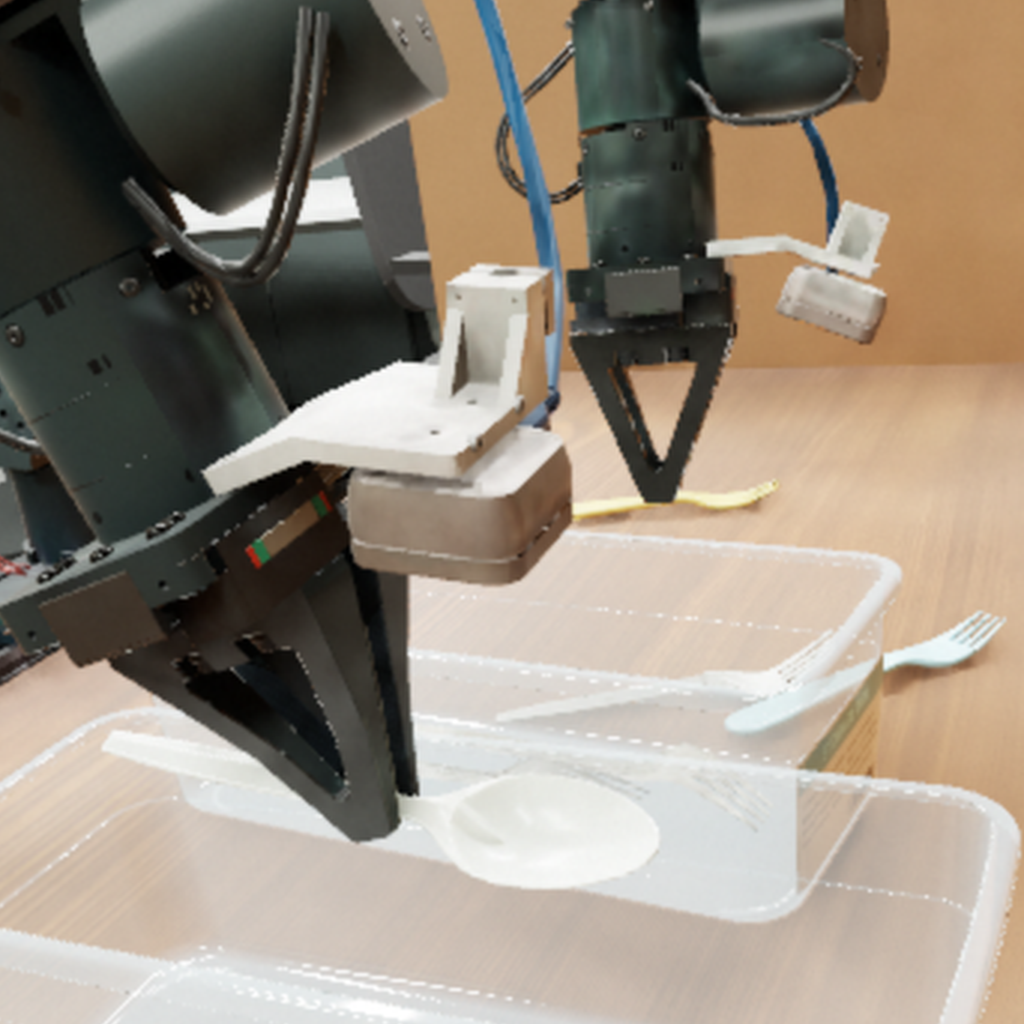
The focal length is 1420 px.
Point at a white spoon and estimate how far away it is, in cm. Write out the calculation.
Pixel: (606, 842)
Edge pixels: (428, 832), (658, 832)
Span in the image = 658 - 428 = 230 px
Actual span ≈ 6.1 cm
Distance from the camera = focal length × actual span / span in the image = 1420 × 6.1 / 230 = 37.7 cm
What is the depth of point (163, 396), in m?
0.323
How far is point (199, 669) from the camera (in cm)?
36.0
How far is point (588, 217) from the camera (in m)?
0.609
